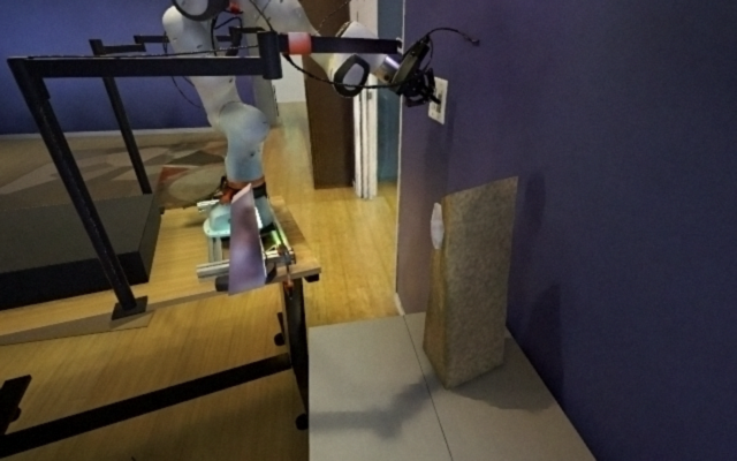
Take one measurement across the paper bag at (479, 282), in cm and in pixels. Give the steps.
Real span ≈ 14.9 cm
Edges: (429, 279), (507, 285)
Span in the image = sqrt((507 - 429)^2 + (285 - 279)^2) = 78 px
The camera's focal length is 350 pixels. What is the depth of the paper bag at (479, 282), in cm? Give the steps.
Distance = focal length * real span / span in the image = 350 * 14.9 / 78 = 66.9 cm
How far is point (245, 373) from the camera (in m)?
1.461
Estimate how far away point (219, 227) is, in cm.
110.6
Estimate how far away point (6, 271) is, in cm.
80.4
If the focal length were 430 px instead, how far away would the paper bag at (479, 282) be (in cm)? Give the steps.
Distance = focal length * real span / span in the image = 430 * 14.9 / 78 = 82.1 cm
